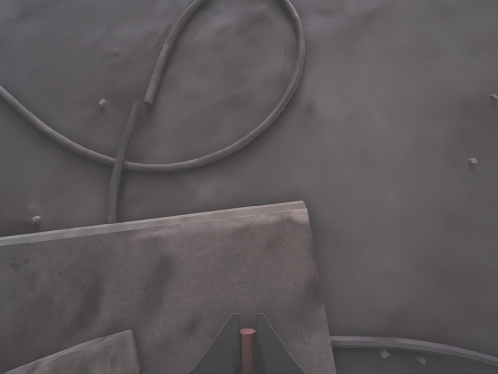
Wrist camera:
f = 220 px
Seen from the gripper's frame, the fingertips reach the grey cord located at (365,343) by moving 5.7 cm to the right, 2.4 cm down and 1.8 cm forward.
